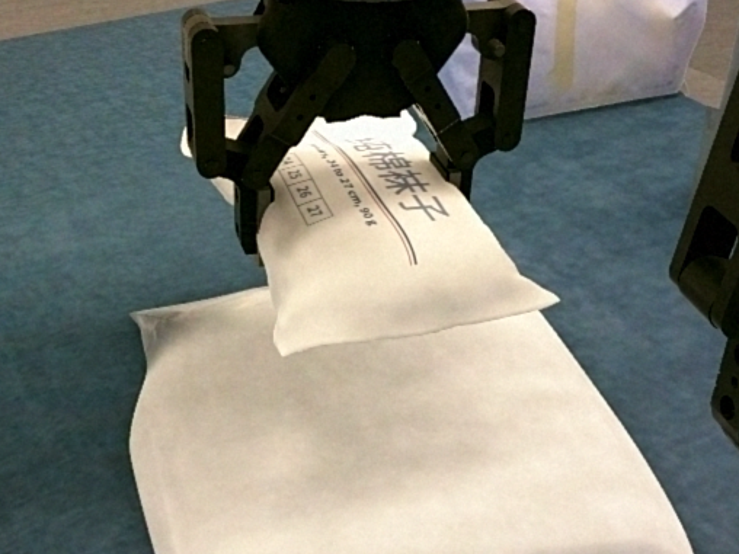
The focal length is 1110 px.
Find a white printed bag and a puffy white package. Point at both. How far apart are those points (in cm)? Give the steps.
White printed bag: at (383, 242), depth ≈ 42.3 cm
Puffy white package: at (397, 500), depth ≈ 43.7 cm
Gap across the image ≈ 10.0 cm
Depth gap = 43.7 - 42.3 = 1.4 cm
Distance = √(gap across the image² + depth gap²) = √(10.0² + 1.4²) = 10.1 cm
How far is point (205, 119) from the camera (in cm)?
42.3
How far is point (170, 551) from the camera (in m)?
0.428
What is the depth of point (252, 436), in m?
0.470
